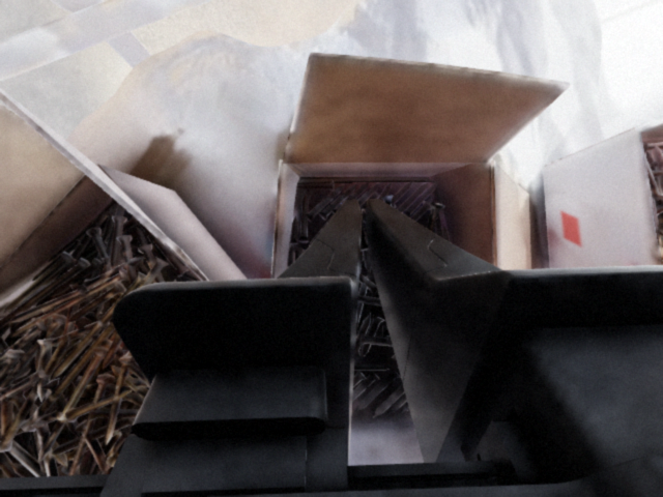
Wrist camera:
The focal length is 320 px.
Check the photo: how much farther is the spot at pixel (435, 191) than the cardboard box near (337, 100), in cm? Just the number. 6.3
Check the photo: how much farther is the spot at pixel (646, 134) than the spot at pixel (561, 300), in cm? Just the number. 8.4
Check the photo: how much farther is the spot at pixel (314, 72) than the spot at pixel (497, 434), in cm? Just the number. 4.2
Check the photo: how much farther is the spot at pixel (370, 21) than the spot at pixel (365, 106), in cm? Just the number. 8.3
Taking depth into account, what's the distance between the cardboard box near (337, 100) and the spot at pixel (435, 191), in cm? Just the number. 8.1
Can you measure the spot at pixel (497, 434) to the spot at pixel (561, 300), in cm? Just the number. 1.9
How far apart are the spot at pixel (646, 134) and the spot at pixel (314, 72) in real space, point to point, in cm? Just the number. 13.2
